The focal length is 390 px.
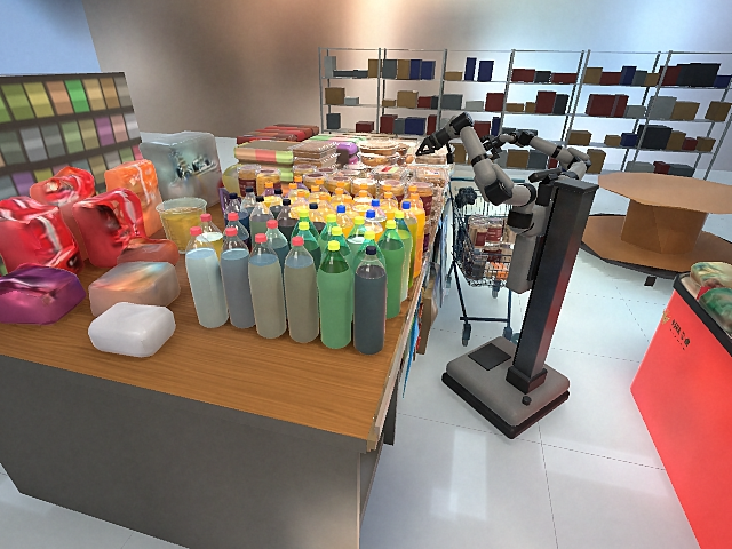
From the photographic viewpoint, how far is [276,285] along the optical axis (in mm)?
1148

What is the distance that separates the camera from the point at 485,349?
2.237 m

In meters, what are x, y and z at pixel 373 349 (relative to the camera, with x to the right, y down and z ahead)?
(0.022, 0.219, 1.151)

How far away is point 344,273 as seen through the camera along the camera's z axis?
3.529 ft

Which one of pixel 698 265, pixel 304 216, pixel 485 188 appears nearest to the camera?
pixel 304 216

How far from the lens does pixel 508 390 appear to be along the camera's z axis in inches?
77.49

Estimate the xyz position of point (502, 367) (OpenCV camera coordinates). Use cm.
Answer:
(73.4, 50.1, 211.5)

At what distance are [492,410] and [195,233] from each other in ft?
5.195

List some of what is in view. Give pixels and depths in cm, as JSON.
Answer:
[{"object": "dark drink bottle", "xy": [367, 316], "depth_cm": 109.2}, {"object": "water bottle", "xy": [264, 285], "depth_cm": 112.9}, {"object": "green drink bottle", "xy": [328, 286], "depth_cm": 107.4}, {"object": "wire shopping cart", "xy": [462, 198], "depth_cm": 268.0}]

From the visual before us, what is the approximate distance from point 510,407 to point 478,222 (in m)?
1.112

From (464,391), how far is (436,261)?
1021 mm

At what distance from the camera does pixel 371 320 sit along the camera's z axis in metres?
1.099

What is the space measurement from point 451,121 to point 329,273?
2.716 feet

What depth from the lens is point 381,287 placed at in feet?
3.481

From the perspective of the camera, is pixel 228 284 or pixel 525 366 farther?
pixel 525 366

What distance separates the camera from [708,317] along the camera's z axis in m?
1.629

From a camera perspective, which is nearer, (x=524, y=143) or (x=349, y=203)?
(x=349, y=203)

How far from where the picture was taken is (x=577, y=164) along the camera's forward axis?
1826 mm
